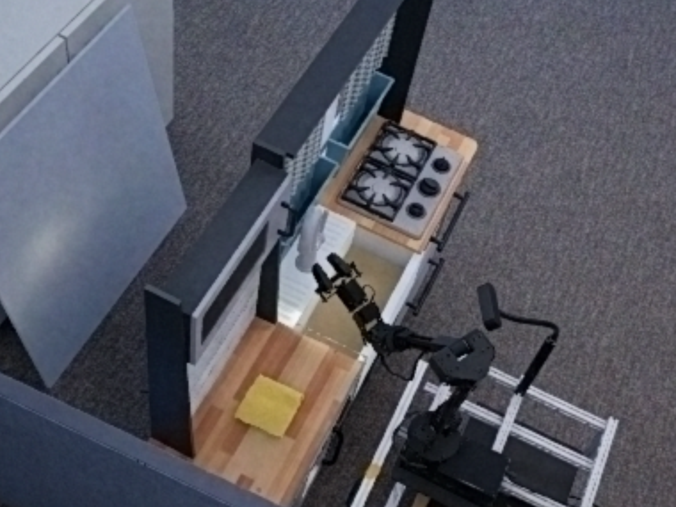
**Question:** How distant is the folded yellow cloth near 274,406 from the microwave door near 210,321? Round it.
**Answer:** 42 centimetres

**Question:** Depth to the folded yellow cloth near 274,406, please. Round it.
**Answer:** 192 centimetres

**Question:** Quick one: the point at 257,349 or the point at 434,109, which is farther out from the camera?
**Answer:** the point at 434,109

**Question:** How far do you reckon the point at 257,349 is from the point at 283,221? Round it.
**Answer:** 38 centimetres

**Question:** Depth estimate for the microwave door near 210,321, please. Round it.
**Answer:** 156 centimetres

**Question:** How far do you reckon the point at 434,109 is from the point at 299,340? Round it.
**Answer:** 139 centimetres

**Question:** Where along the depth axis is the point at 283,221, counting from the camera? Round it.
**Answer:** 172 centimetres

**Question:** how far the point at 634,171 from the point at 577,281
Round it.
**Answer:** 52 centimetres

